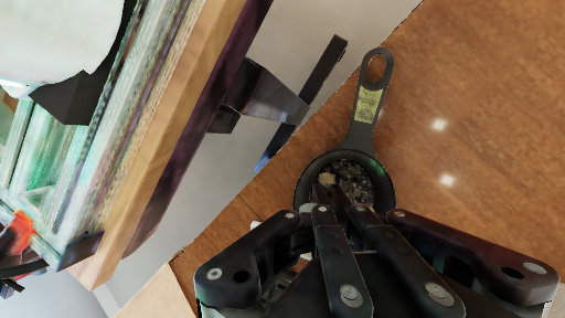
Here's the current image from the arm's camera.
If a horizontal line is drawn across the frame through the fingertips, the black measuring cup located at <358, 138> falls above it.
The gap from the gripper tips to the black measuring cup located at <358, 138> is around 5.2 centimeters.
